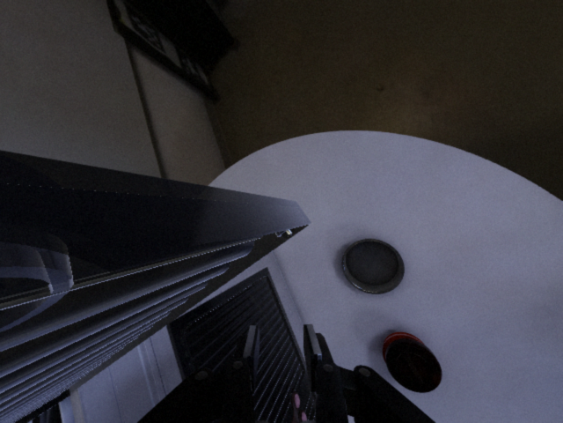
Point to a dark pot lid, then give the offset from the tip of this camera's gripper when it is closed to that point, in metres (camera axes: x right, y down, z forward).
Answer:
(411, 355), offset (0.188, 0.114, 0.132)

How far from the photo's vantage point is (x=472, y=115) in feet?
2.77

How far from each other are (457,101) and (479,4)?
1.337 ft

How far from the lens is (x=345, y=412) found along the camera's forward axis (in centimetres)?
7.6

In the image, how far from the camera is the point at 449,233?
11.76 inches

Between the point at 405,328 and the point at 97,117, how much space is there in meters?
1.01

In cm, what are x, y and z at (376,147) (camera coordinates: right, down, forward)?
(16.6, -11.1, 33.8)

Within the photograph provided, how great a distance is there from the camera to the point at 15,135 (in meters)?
0.46

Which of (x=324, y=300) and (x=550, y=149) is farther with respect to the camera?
(x=550, y=149)

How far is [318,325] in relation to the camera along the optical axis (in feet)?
1.24

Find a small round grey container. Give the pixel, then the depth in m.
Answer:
[383, 260], 0.327 m

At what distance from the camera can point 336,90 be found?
3.510 feet

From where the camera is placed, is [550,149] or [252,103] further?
[252,103]

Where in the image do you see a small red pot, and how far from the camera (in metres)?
(391, 338), 0.302 metres

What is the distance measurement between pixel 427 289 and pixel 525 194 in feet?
0.61

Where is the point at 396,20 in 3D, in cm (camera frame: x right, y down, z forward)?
(56.7, -94.0, 95.9)

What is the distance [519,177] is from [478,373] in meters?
0.29

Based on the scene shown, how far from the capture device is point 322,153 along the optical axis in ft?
1.23

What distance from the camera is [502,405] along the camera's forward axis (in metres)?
0.28

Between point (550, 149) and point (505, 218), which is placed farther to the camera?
point (550, 149)
